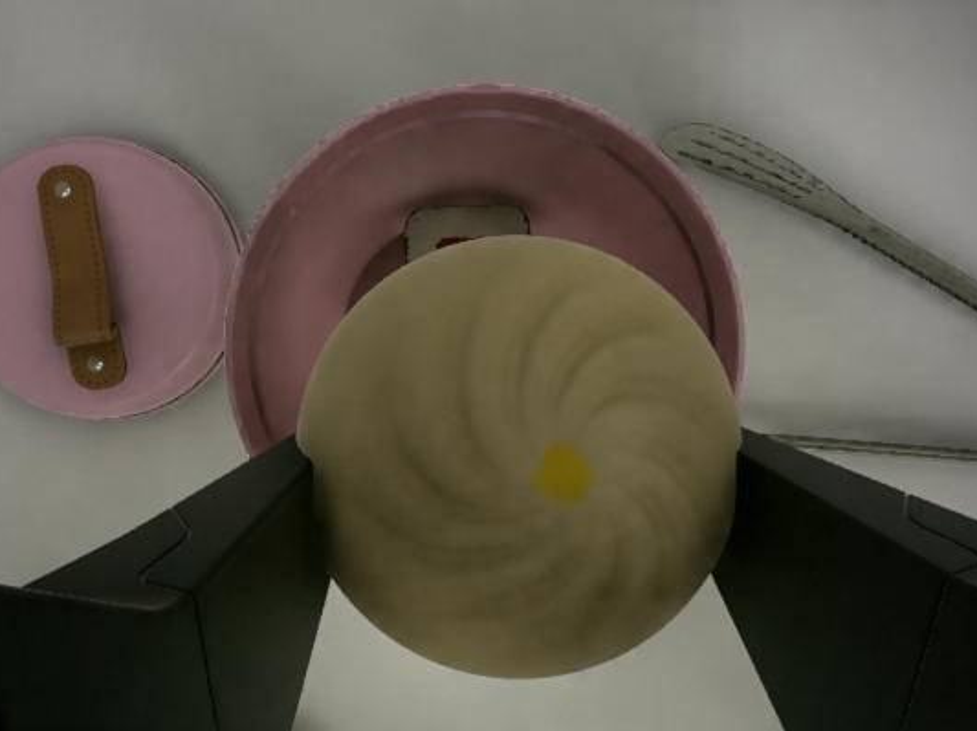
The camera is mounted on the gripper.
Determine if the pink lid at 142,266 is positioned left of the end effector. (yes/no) yes
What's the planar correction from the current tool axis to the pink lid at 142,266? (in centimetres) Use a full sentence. To center the pink lid at 142,266 on the tool axis, the gripper moves 12.1 cm to the left and 1.4 cm down.
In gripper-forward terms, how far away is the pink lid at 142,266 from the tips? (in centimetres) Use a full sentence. To be level with the pink lid at 142,266, the gripper must still advance 17.3 cm.
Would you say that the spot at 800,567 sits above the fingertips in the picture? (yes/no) No.
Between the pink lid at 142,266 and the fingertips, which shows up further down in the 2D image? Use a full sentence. In the 2D image, the fingertips appear further down.
